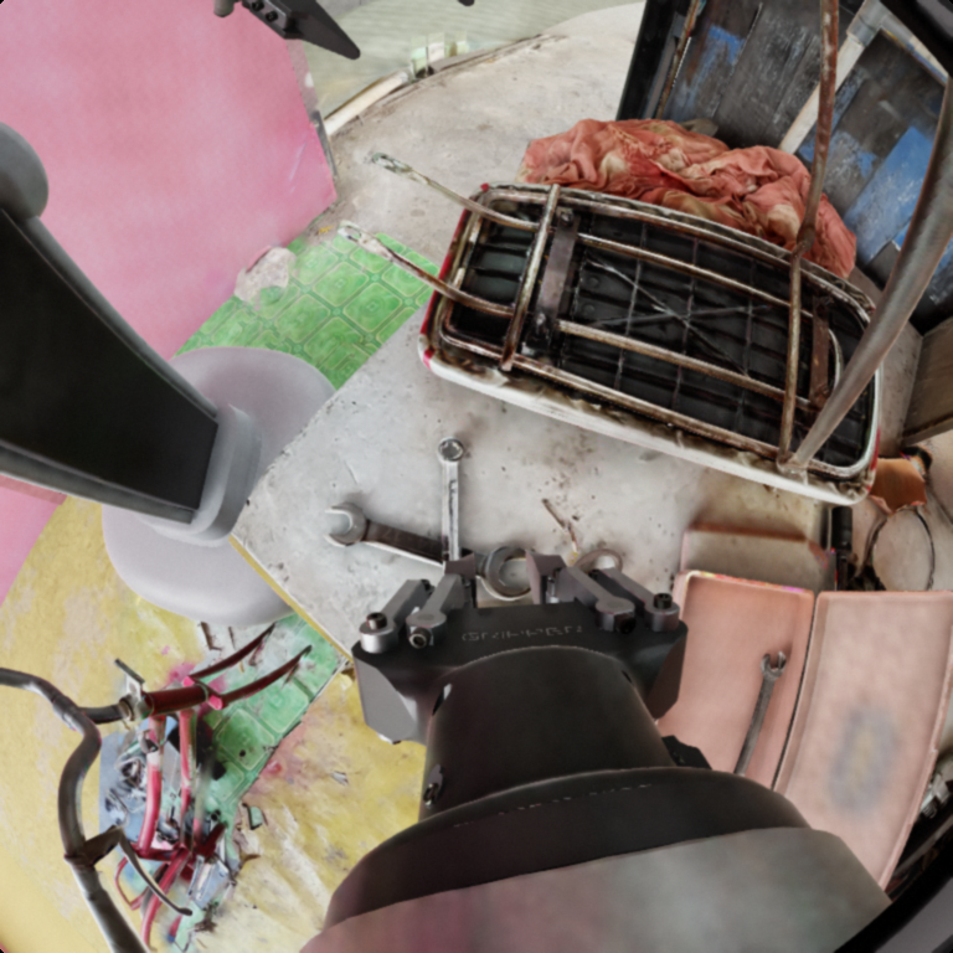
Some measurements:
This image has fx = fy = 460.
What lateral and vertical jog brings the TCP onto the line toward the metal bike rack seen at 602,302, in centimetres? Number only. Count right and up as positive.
[7.3, 14.7]
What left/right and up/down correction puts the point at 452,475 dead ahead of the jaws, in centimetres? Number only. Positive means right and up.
[-2.6, 3.2]
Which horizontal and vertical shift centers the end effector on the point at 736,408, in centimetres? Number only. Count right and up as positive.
[16.1, 7.9]
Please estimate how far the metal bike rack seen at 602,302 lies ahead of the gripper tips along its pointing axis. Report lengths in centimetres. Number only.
6.9
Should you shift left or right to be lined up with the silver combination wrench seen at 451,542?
left
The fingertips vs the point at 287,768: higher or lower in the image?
higher
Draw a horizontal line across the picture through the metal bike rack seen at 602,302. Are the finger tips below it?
yes
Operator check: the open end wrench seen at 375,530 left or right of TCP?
left
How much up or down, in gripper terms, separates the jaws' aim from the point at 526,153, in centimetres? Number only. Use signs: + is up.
33.2
